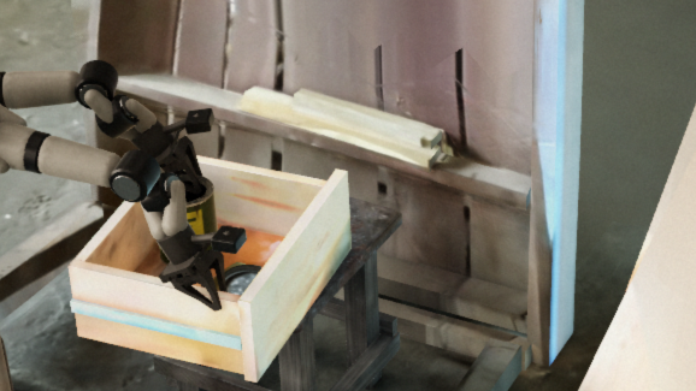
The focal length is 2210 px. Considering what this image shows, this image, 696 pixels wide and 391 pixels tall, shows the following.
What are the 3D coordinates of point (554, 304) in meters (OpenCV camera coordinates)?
(0.372, 0.197, 3.990)

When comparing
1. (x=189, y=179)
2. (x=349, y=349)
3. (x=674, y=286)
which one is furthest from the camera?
(x=349, y=349)

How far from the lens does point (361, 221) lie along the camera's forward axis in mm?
3837

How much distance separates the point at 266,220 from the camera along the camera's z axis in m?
3.77

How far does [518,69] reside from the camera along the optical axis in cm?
384.6

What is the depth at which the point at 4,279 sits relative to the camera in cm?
410.1

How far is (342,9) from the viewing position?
13.023ft

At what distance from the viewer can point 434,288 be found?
4111mm

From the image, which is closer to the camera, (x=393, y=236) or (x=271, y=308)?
(x=271, y=308)

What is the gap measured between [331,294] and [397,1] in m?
0.56

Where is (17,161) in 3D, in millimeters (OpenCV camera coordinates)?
(-506, -52, 3393)

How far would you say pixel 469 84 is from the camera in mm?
3917

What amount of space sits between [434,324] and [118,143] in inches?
29.80

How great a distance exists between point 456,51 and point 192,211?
59.5 centimetres

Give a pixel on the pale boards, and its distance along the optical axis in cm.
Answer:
(418,150), 396.6 cm

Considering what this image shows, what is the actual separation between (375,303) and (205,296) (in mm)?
572

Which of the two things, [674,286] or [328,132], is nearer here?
[674,286]

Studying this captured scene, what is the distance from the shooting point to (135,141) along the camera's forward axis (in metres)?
3.62
